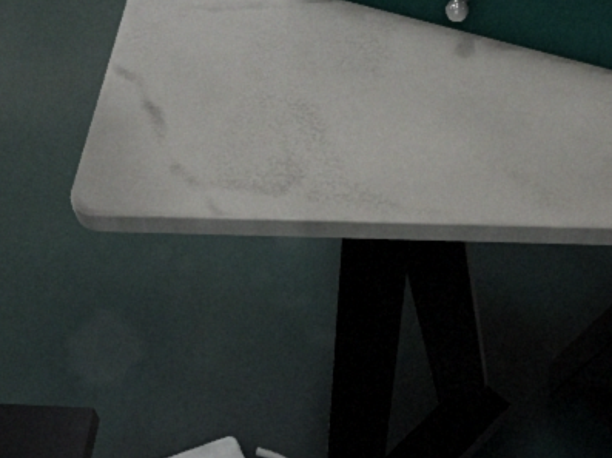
<question>Tell me how far into the scene the spot at (205, 451) sits, measured from the camera. Report lengths in centimeters. Round it.</question>
<answer>120 centimetres</answer>
<question>In terms of distance from the camera, by what margin does the spot at (430, 2) exceed the spot at (34, 440), in centimeters? Round it.</question>
<answer>15 centimetres</answer>
<question>How far does the camera sit from the spot at (484, 36), in centimeters? Round it.</question>
<answer>61 centimetres</answer>
